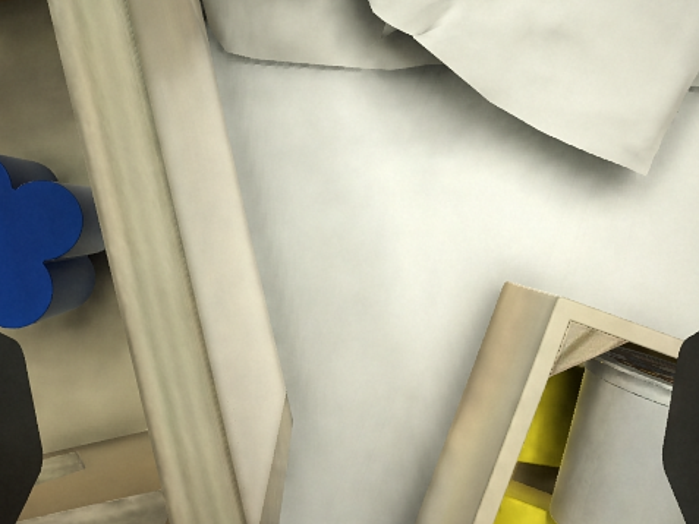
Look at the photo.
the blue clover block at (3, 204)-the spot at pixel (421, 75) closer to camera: the blue clover block at (3, 204)
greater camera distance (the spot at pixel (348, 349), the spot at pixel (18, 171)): the spot at pixel (348, 349)
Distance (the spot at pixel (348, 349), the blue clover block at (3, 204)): 10.4 cm
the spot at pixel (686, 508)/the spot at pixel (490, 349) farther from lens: the spot at pixel (490, 349)
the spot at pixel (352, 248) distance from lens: 27.8 cm
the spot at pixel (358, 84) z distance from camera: 27.7 cm
